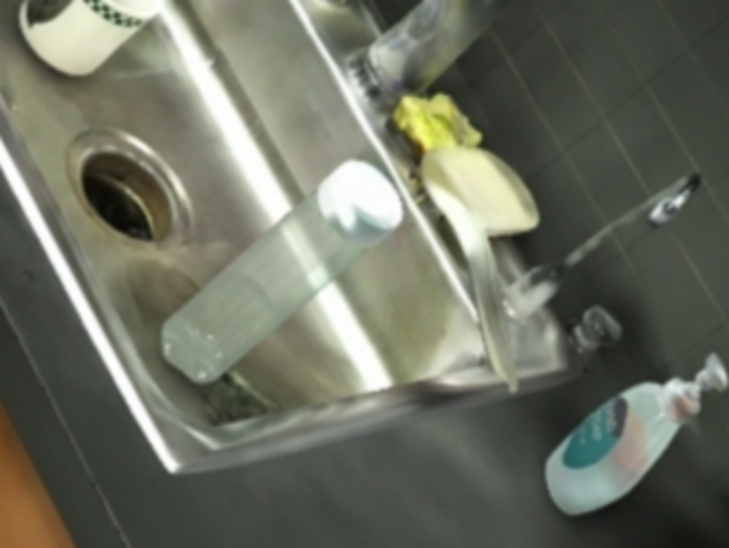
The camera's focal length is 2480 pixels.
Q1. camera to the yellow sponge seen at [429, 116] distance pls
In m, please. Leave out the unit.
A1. 1.9

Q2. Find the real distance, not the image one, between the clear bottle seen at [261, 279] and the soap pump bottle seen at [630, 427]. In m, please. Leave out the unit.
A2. 0.3

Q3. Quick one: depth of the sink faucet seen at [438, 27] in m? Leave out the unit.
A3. 1.9

